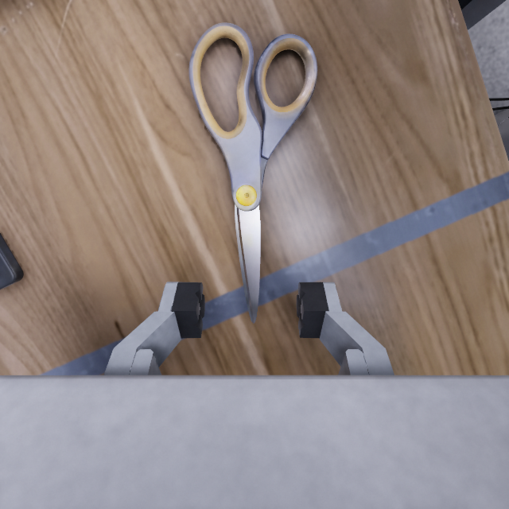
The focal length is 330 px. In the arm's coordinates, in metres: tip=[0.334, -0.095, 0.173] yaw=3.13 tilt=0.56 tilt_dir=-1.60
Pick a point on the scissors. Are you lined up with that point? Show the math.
Scissors: at (239, 143)
Going straight down, the gripper lands at: (250, 254)
Offset right in the picture ≈ -0.007 m
Offset up in the picture ≈ 0.075 m
Picture right, in the arm's axes = (cos(yaw), sin(yaw)) = (cos(3.13), sin(3.13)) = (-1.000, 0.012)
Picture up, in the arm's axes = (-sin(yaw), cos(yaw)) = (-0.012, -1.000)
Move = offset right · picture right + offset up · picture up = -0.007 · (-1.000, 0.012) + 0.075 · (-0.012, -1.000) = (0.006, -0.075) m
Target = tip + move = (0.334, -0.095) + (0.006, -0.075) = (0.340, -0.170) m
Distance to move = √(0.006² + (-0.075)²) = 0.075 m
Lined up (within 0.02 m)? 0.075 ≥ 0.02, so no
